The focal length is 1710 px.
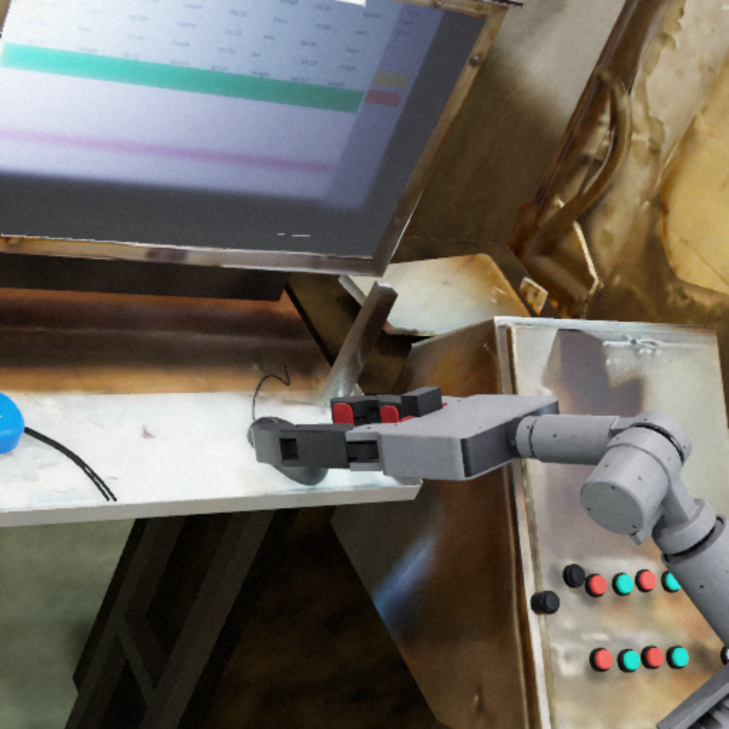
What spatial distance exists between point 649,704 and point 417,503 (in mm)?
370

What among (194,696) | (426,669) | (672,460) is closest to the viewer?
(672,460)

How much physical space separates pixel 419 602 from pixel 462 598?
9.1cm

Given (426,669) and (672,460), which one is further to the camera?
(426,669)

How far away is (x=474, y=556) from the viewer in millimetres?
1987

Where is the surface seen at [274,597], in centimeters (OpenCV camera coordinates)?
(-12.4, 31.9, 233.6)

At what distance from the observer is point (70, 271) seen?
6.557ft

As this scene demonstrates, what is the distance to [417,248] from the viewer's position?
2482mm

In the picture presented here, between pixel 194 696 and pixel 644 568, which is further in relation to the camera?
pixel 194 696

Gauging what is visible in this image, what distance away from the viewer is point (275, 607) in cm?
235.3

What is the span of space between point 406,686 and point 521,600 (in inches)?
29.90

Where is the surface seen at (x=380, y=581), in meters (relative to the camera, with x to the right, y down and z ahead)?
(0.021, 0.275, 2.159)

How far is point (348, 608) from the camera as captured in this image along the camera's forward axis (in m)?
2.424

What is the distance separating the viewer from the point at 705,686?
162.5 cm

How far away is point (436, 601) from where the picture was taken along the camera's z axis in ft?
6.731

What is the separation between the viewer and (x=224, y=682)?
2420 millimetres

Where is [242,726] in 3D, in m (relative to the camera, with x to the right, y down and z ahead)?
(-0.179, 0.534, 2.513)

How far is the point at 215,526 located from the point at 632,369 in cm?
70.1

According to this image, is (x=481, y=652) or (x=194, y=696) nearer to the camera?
(x=481, y=652)

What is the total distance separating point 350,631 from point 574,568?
0.627 metres

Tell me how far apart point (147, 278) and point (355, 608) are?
2.096 feet

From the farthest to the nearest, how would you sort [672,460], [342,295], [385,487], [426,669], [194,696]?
[194,696] → [342,295] → [426,669] → [385,487] → [672,460]

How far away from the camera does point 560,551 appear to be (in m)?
1.924
